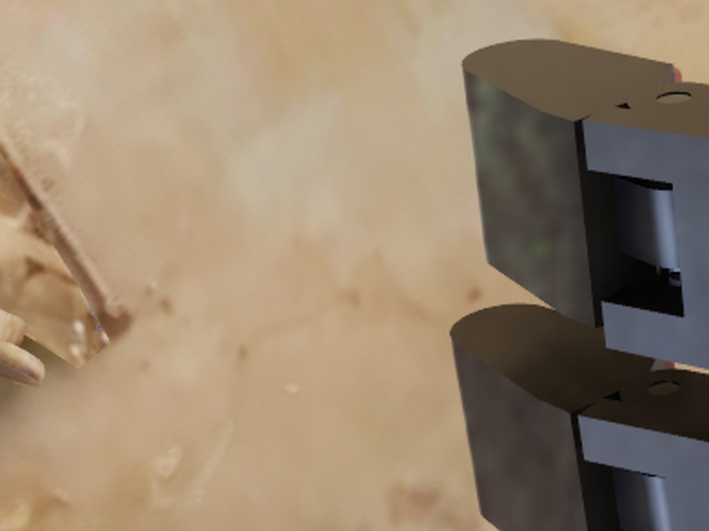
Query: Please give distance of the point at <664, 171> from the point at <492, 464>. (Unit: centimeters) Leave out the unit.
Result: 6.3
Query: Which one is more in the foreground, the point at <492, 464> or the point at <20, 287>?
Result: point at <492, 464>
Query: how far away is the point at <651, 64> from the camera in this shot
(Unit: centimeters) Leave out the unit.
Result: 31.1
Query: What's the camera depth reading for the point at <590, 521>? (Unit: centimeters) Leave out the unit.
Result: 31.7
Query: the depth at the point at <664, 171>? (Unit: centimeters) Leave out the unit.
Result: 28.7
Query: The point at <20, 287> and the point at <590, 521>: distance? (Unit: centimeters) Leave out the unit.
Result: 16.6
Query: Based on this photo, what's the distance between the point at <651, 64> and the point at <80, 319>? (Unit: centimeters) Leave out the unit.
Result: 16.9
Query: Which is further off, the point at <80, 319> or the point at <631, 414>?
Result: point at <80, 319>
